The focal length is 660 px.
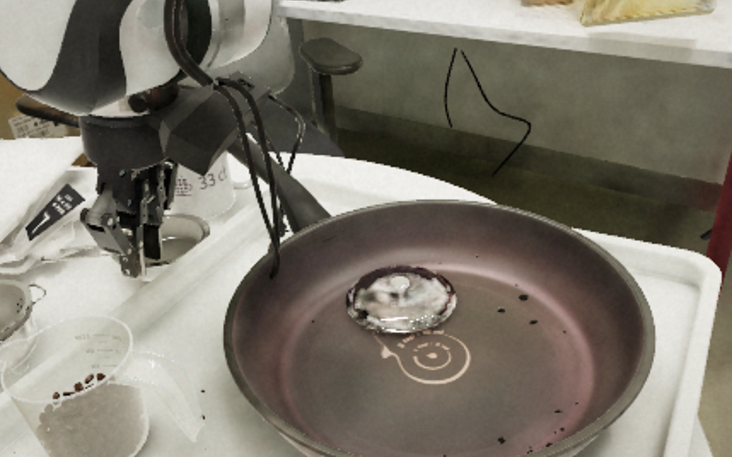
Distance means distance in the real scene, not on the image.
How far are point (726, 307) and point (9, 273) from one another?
62.59 inches

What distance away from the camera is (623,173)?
6.959ft

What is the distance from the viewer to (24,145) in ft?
2.497

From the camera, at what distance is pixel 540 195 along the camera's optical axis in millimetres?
2174

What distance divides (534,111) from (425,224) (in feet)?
5.657

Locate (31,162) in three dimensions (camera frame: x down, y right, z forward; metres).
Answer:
(-0.074, -0.374, 0.726)

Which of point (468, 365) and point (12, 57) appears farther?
point (468, 365)

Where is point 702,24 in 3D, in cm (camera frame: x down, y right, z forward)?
(-36.9, 60.9, 119.6)

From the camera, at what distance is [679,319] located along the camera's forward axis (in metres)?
0.542

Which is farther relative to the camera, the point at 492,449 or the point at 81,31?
the point at 492,449

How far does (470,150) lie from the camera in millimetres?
2439

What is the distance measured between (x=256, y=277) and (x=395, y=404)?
0.156 metres

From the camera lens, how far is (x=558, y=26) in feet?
4.119

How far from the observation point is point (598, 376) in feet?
1.589

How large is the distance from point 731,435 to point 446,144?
1.448 metres

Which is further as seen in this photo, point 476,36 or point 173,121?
point 476,36

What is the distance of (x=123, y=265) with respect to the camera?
0.595m
